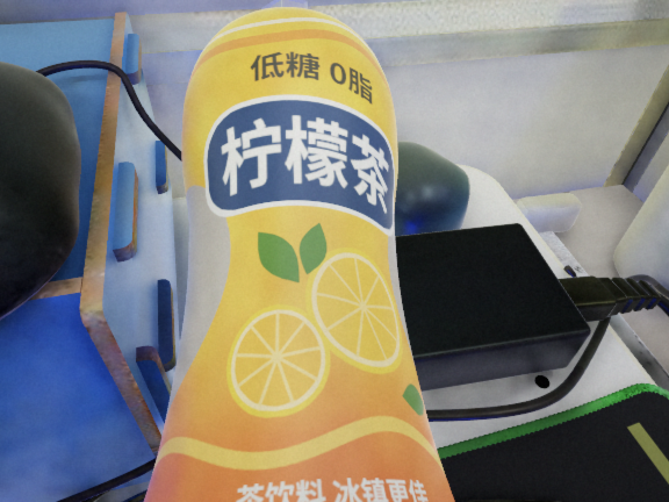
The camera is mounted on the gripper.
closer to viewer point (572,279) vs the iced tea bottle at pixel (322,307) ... The iced tea bottle at pixel (322,307).
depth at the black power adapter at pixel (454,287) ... 24 cm.
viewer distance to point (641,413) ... 23 cm.
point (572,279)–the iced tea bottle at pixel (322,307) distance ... 20 cm.
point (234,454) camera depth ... 8 cm.
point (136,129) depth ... 22 cm.
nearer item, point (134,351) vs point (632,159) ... Point (134,351).
